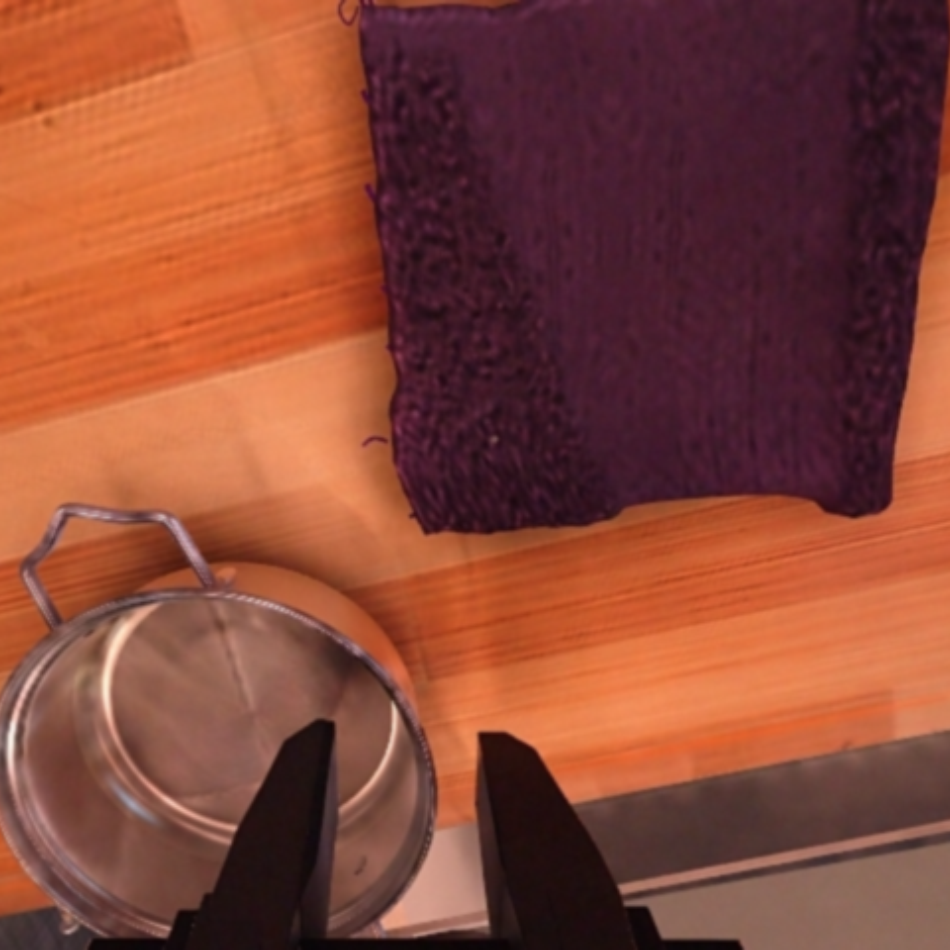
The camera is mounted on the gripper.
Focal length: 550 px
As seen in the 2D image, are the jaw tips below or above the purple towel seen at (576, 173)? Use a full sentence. The jaw tips appear below the purple towel seen at (576, 173) in the 2D image.
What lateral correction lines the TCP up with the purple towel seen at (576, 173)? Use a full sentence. The off-center distance of the purple towel from the gripper centerline is 3.1 centimetres to the right.
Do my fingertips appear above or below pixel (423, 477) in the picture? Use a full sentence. The fingertips appear below pixel (423, 477) in the picture.
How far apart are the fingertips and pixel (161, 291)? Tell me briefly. Measured from the fingertips, pixel (161, 291) is 12.0 centimetres away.
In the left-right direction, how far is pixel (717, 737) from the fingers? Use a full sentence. The left-right offset of pixel (717, 737) with respect to the end effector is 8.2 centimetres to the right.
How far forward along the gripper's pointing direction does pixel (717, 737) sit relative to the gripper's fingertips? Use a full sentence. Pixel (717, 737) lies ahead of the gripper tips, along the gripper axis, by 2.3 centimetres.
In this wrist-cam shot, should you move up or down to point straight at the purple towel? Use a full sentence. In the wrist camera image, pointing straight at the purple towel requires the gripper to move up.
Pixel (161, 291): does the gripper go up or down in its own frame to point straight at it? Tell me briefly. Move the gripper up.
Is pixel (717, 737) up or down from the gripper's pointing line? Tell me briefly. Move the gripper down.
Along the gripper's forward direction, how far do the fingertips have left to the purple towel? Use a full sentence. Along the tool axis, the purple towel sits beyond the tool tip by 1.6 centimetres.
